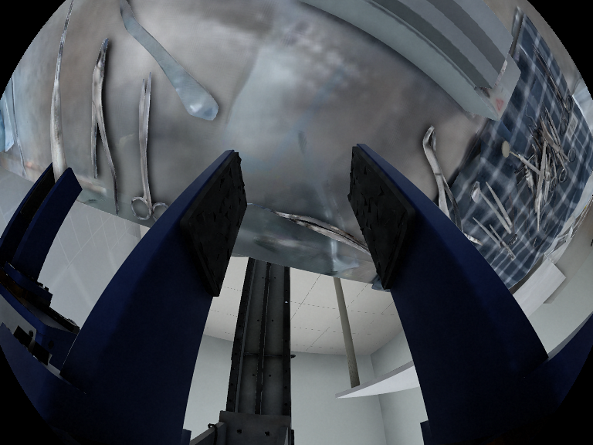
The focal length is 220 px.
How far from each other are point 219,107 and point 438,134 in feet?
0.657

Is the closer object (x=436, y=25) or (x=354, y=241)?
(x=436, y=25)

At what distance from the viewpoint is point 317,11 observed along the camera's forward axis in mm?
114

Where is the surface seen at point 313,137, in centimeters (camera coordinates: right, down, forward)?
(1.4, -7.1, 17.6)

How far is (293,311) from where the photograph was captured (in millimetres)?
1848

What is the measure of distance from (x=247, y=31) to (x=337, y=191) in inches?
6.46

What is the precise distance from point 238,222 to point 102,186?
0.241 meters

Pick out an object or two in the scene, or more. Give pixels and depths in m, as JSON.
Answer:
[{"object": "pale blue-grey strip", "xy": [200, 102], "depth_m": 0.152}, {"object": "slender metal instrument", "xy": [143, 117], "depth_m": 0.151}, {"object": "metal surgical instrument", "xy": [96, 92], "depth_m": 0.123}]

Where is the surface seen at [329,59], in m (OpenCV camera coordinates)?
(0.026, -0.127, 0.139)

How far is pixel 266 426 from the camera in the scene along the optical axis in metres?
0.287

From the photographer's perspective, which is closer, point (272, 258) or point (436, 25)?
point (436, 25)

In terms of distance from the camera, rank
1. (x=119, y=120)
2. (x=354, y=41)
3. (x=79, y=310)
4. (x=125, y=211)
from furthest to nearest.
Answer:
(x=79, y=310) > (x=125, y=211) > (x=119, y=120) > (x=354, y=41)

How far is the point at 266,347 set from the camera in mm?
500

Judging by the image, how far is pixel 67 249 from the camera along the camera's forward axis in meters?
0.574

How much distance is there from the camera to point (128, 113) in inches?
5.89

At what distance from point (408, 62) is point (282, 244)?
21.9 centimetres

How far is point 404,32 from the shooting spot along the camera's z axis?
3.50 inches

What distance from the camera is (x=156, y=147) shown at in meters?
0.173
